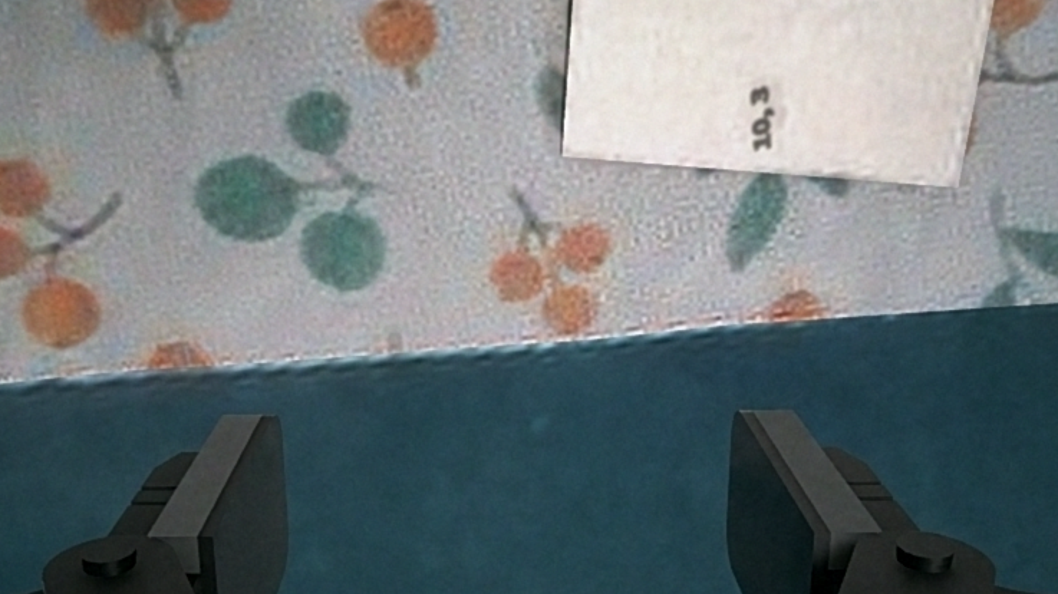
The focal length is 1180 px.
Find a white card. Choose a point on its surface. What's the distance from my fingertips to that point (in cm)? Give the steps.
Where the fingertips would meet: pixel (506, 488), depth ≈ 15.2 cm
White card: pixel (834, 6), depth ≈ 40.0 cm
Forward = object depth - fingertip depth = 40.0 - 15.2 = 24.8 cm
Right of the fingertips ≈ 12.2 cm
Down from the fingertips ≈ -12.9 cm
Total distance = √(forward² + right² + down²) = √(24.8² + 12.2² + (-12.9)²) = 30.5 cm
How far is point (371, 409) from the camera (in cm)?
45.2
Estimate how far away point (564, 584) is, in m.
0.471
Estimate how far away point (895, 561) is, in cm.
10.7
